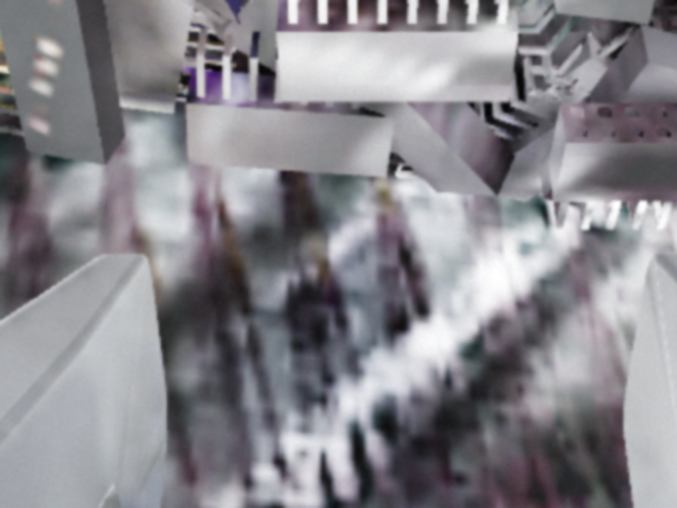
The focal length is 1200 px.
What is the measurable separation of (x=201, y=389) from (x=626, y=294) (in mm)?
49

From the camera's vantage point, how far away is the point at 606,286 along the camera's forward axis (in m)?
0.134

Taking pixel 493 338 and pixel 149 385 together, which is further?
pixel 493 338

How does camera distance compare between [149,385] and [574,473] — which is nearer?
[149,385]

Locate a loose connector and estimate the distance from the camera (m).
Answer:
(322, 40), 0.103 m

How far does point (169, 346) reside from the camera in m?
0.118

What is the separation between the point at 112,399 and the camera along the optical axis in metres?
0.063

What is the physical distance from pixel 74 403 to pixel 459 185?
77mm

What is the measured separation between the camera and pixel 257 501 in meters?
0.110

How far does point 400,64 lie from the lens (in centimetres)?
10.5

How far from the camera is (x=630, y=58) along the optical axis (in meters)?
0.111

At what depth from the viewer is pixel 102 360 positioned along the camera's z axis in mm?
60

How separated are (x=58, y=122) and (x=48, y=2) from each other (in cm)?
1.4

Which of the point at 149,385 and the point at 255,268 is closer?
the point at 149,385

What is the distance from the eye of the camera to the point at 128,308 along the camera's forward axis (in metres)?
0.067

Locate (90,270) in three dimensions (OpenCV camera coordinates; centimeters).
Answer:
(-1.4, 0.1, 6.8)

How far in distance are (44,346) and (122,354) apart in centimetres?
1.0

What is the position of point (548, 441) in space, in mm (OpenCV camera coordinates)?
(21, 19, 120)
